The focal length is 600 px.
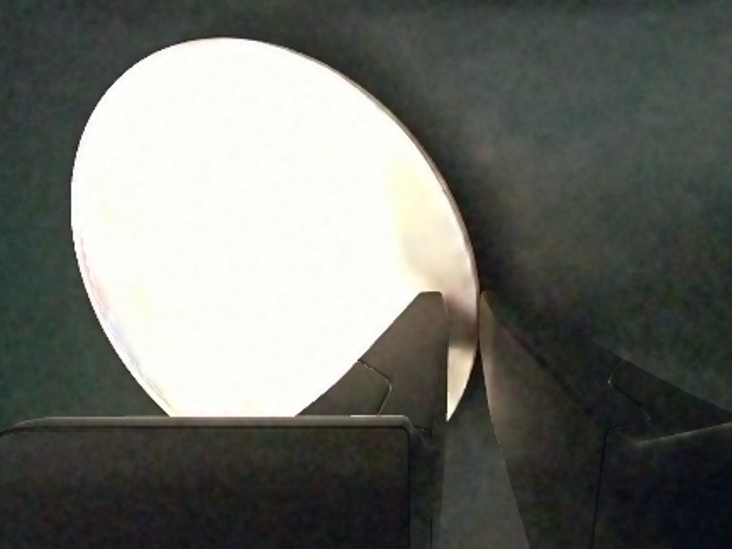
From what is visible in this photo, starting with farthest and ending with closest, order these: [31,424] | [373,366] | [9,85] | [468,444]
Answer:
[9,85] > [468,444] > [373,366] > [31,424]

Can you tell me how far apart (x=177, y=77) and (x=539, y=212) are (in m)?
0.073

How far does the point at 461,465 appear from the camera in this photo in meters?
0.134

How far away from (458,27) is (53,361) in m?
0.157

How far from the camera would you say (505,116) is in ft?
0.334

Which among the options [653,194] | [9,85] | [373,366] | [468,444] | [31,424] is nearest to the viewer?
[31,424]

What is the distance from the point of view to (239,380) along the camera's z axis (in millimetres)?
146

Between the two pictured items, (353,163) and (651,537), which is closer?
(651,537)

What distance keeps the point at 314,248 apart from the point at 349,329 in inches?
0.74

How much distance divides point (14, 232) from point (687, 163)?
170 mm

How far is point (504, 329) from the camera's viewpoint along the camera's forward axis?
3.51 inches

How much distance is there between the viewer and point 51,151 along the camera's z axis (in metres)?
0.154

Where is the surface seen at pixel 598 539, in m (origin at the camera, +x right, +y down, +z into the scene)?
(0.023, 0.026, 0.063)

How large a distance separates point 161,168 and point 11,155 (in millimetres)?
60

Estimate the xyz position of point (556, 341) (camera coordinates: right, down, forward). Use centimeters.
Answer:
(2.6, 0.9, 8.2)

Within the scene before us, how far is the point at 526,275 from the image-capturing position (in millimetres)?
111

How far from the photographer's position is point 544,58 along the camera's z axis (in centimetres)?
9.6

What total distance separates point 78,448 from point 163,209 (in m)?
0.106

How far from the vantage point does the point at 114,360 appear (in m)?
0.174

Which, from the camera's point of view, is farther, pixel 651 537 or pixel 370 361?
pixel 370 361

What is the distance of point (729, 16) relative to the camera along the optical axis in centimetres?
8.3

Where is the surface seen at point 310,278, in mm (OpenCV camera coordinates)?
(-12, 1, 128)
